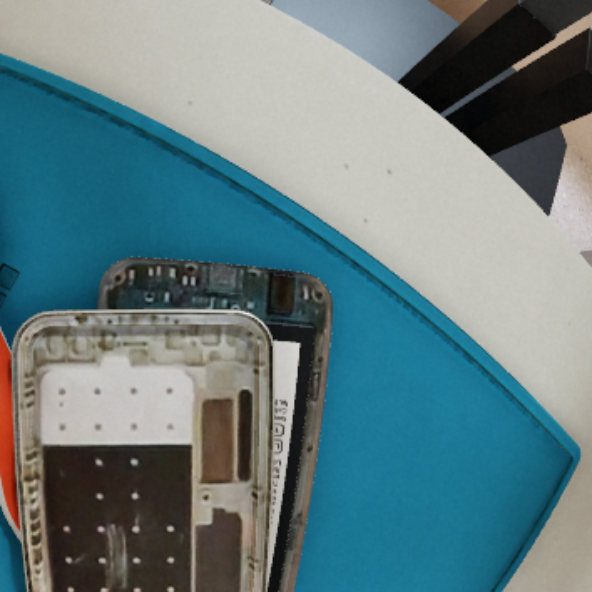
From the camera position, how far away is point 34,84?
0.403 feet

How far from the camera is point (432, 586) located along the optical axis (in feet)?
0.506

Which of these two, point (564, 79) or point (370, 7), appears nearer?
point (564, 79)

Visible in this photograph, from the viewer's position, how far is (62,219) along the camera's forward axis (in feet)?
0.404

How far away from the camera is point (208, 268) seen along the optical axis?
13.2 cm

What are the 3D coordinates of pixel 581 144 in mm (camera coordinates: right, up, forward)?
(868, 481, 1203)

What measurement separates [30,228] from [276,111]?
85mm

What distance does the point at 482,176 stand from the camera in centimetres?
16.9

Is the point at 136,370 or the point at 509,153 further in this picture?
the point at 509,153

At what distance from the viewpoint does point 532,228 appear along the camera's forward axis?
0.175 meters

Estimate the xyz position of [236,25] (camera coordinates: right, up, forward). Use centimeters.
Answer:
(-1.4, 9.4, 14.5)

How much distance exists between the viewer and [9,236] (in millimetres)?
118

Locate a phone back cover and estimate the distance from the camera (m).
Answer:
(116, 535), 0.110 m

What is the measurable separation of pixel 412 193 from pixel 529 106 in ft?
1.533

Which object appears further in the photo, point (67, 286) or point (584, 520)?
point (584, 520)

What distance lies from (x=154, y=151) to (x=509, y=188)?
5.19 inches

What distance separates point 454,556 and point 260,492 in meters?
0.093

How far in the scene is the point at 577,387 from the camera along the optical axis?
181 millimetres
